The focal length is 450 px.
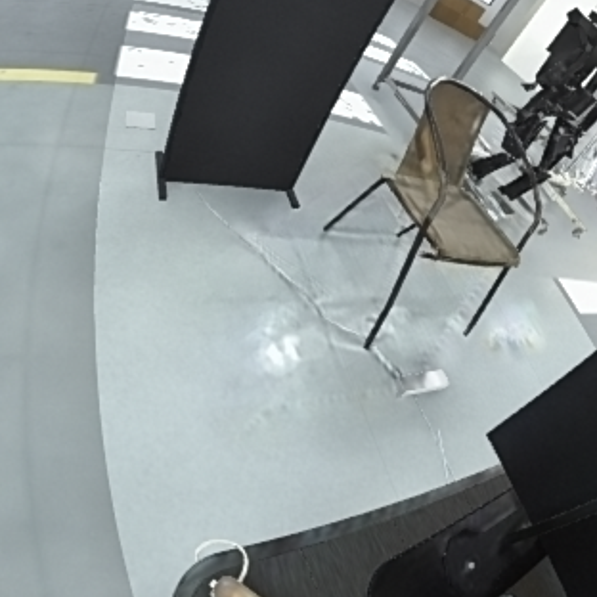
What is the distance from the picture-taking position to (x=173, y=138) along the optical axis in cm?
141.4

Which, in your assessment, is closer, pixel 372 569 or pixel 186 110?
pixel 372 569

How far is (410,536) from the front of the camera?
30.4 cm

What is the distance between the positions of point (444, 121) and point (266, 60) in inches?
24.30

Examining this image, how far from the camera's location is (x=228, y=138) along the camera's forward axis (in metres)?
1.48

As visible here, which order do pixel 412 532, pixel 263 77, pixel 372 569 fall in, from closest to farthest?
pixel 372 569
pixel 412 532
pixel 263 77

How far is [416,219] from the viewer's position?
3.951ft

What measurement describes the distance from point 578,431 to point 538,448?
4.6 cm

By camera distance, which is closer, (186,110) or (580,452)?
(580,452)

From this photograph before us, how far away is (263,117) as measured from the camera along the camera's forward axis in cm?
145.2

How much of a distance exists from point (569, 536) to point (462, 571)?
0.11 meters

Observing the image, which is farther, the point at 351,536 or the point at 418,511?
the point at 418,511

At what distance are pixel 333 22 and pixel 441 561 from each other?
4.617 ft

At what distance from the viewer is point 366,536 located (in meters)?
0.29

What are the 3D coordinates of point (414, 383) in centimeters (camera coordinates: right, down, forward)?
(35.8, 26.5, 133.9)

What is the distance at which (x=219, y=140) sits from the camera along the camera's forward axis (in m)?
1.48

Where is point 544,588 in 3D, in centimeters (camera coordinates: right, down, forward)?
(21.4, 26.5, 30.0)

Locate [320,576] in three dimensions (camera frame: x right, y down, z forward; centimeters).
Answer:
(0.9, 18.9, 26.4)

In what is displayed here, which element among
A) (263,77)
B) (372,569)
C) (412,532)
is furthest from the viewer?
(263,77)

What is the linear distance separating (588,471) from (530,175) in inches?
51.75

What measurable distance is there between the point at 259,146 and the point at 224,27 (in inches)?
18.99

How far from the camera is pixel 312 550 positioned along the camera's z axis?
276 millimetres

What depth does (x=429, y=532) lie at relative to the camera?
1.020 ft
